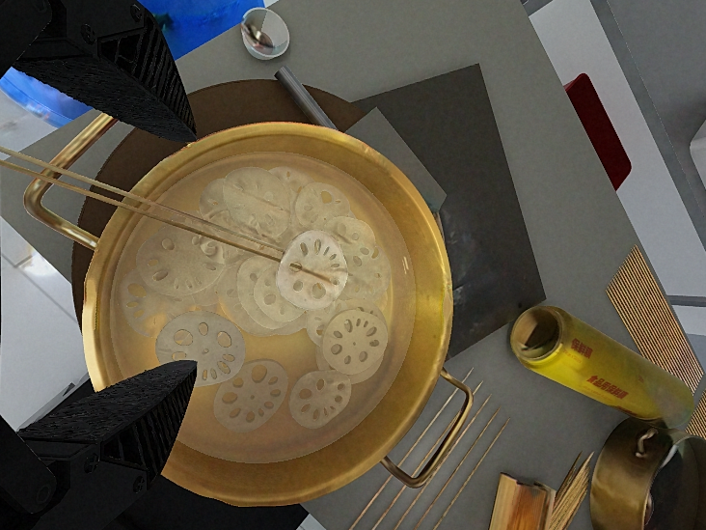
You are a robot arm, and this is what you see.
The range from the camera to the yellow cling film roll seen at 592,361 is 60.8cm.
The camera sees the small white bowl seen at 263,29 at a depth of 50.2cm.
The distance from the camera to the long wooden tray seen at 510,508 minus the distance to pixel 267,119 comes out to 20.8cm.
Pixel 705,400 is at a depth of 95.9cm.
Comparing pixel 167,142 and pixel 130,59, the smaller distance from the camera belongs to pixel 130,59.
